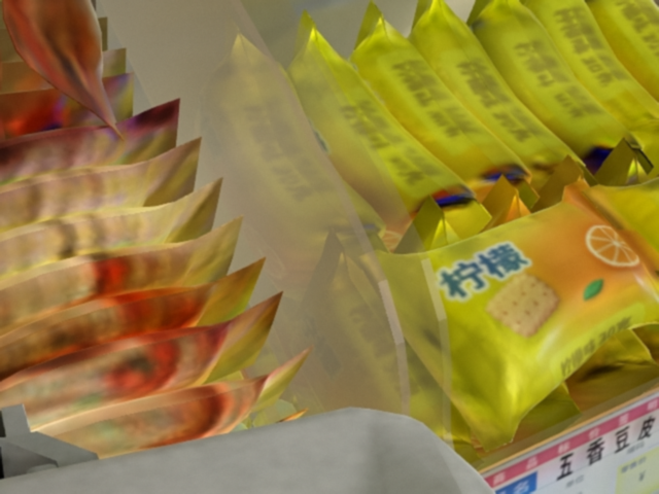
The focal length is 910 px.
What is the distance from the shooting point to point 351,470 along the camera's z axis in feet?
0.534

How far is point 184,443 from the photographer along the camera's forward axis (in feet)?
0.568

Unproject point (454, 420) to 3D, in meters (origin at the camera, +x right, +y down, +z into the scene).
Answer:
(0.039, 0.054, 0.283)

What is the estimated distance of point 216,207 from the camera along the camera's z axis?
0.314 metres

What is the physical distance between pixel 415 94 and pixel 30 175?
16.1cm

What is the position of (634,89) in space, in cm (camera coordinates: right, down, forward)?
(13.3, -6.9, 39.8)

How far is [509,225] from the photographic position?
308 millimetres

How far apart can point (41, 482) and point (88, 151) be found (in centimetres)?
15.7

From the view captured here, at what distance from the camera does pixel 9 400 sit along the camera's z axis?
24.7 cm

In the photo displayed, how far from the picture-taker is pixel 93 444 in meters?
0.245

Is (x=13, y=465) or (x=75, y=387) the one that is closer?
(x=13, y=465)

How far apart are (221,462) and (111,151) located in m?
0.165

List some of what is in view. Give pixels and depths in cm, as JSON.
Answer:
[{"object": "yellow snack packet", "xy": [540, 148], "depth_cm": 36.8}]

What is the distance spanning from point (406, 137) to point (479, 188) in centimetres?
3.5

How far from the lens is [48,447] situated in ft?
0.612

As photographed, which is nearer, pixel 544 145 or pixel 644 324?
pixel 644 324

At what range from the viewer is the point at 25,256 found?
10.67 inches

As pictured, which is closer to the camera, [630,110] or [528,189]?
[528,189]
